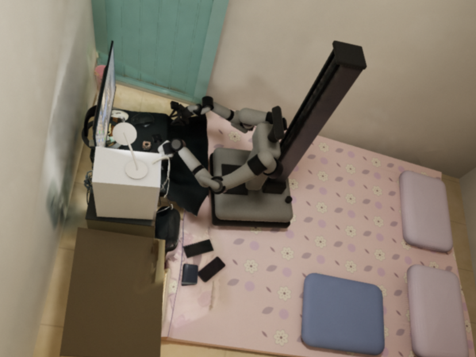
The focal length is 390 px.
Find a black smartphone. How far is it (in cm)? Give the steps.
Location: (212, 265)
Opposite edges: (200, 278), (221, 260)
Apparent size = sqrt((221 - 200)**2 + (278 - 260)**2) = 28 px
Actual size ~ 16.2 cm
Depth = focal length * actual size / apparent size = 390 * 16.2 / 28 = 225.6 cm
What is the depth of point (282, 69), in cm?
246.7
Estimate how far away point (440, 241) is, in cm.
279.0
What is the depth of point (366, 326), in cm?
233.8
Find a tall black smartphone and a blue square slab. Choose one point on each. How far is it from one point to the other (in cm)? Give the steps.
Tall black smartphone: at (195, 248), depth ~ 225.2 cm
Blue square slab: at (342, 318), depth ~ 230.8 cm
Difference across the image ~ 95.3 cm
Depth difference = 230.8 - 225.2 = 5.6 cm
Total distance = sqrt(difference across the image**2 + depth difference**2) = sqrt(95.3**2 + 5.6**2) = 95.5 cm
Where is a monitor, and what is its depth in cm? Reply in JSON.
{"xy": [107, 93], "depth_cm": 188.4}
